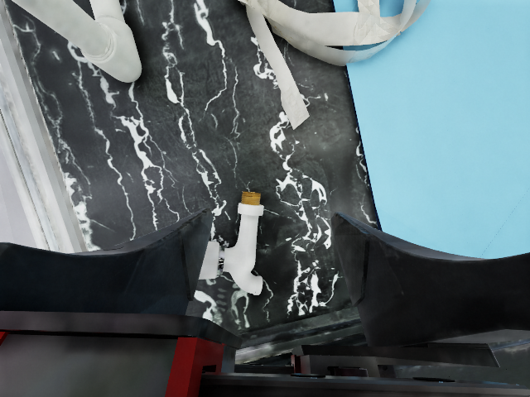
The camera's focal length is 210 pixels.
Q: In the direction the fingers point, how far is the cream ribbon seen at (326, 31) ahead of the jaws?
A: ~166 millimeters
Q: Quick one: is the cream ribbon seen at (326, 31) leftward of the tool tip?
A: no
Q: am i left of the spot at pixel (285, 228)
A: yes
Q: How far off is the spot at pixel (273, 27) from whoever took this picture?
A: ~220 millimeters
